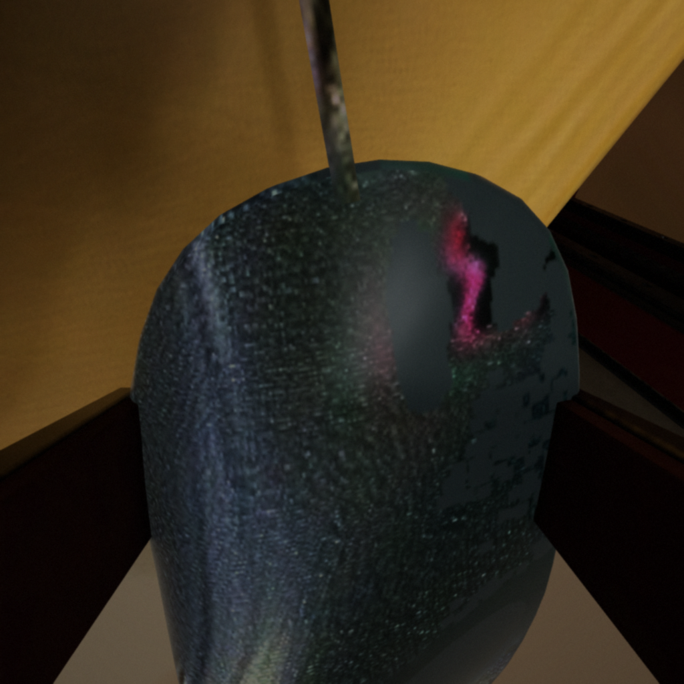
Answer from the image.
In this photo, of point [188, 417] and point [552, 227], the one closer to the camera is point [188, 417].
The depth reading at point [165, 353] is 2.4 inches.
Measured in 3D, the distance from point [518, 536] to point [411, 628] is 0.9 inches.
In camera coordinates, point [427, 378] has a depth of 2.3 inches.
